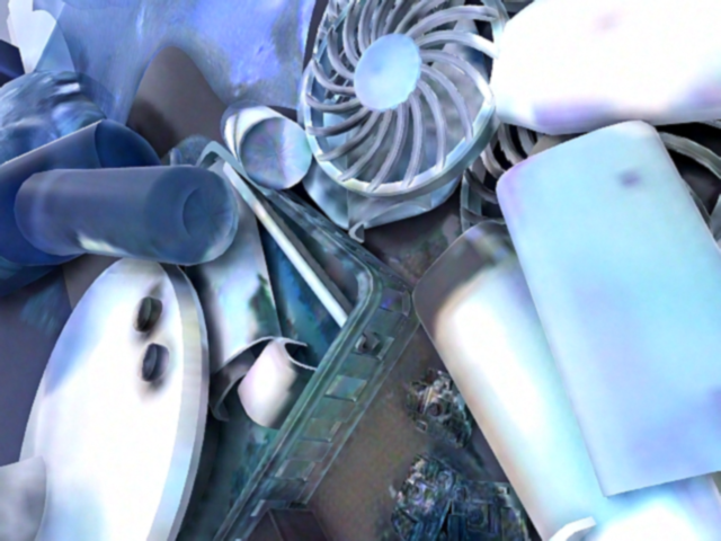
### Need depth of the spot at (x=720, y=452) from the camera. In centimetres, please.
~8.2cm

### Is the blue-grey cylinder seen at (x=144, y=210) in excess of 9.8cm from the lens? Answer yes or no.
yes

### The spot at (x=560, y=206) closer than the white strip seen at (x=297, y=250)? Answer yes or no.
yes

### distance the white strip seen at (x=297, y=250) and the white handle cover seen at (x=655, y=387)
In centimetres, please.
~11.8cm

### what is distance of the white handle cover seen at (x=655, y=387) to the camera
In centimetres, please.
~8.8cm

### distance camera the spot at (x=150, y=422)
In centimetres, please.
~17.1cm

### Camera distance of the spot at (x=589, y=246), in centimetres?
~10.0cm

